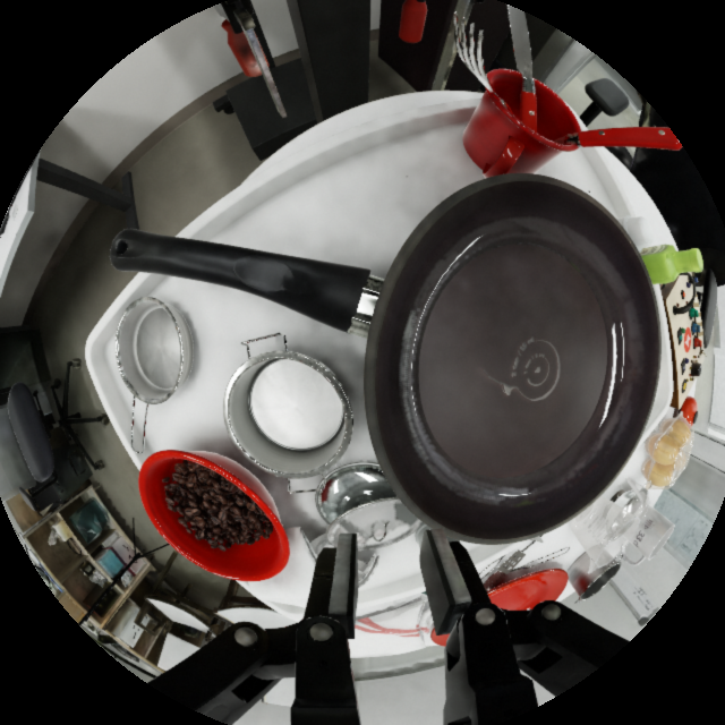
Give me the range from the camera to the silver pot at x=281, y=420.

~22 cm

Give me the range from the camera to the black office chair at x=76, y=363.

~91 cm

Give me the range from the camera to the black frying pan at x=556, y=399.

~21 cm

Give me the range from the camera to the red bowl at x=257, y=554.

~22 cm

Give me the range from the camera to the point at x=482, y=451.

~22 cm

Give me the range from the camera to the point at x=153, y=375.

~21 cm

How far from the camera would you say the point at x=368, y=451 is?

~22 cm

